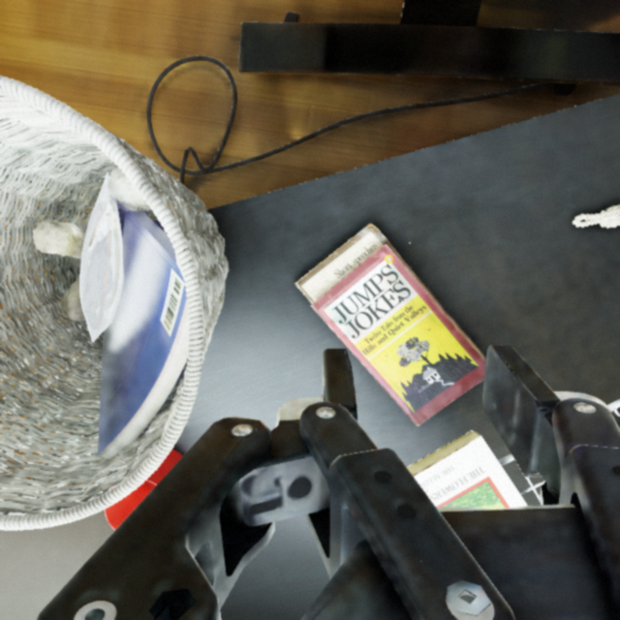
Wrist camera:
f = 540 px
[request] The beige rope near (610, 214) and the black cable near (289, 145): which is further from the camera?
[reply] black cable
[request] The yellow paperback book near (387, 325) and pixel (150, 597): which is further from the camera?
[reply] yellow paperback book near (387, 325)
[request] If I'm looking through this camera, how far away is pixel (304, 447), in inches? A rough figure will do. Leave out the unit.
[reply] 5
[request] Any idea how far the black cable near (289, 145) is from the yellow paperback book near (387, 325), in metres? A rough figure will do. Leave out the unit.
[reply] 0.55
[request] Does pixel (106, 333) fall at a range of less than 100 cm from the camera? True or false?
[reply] True
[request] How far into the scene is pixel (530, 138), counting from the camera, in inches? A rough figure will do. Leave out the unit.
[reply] 21
